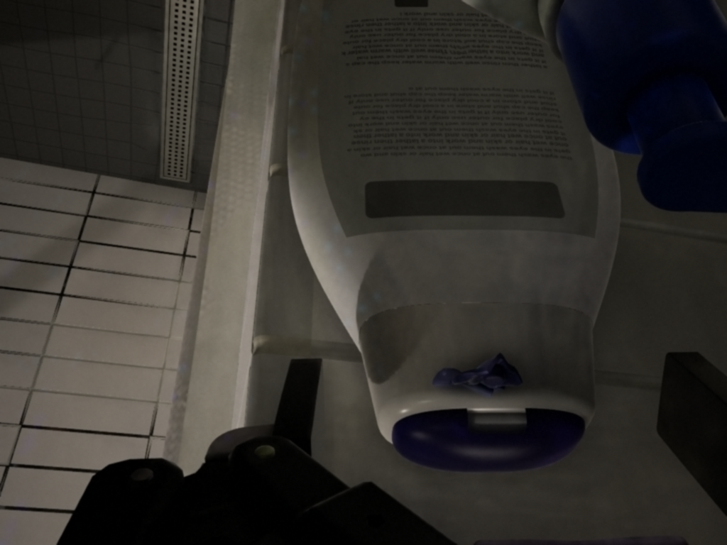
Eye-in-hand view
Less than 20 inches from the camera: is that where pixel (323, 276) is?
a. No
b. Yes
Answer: b.
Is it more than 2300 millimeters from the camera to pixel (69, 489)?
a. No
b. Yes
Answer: a.
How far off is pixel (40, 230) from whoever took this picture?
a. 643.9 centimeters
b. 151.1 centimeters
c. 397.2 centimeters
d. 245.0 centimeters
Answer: b.
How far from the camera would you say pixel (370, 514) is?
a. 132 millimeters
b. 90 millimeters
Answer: b.
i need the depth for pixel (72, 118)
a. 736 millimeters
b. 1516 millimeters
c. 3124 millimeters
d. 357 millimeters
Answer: b.
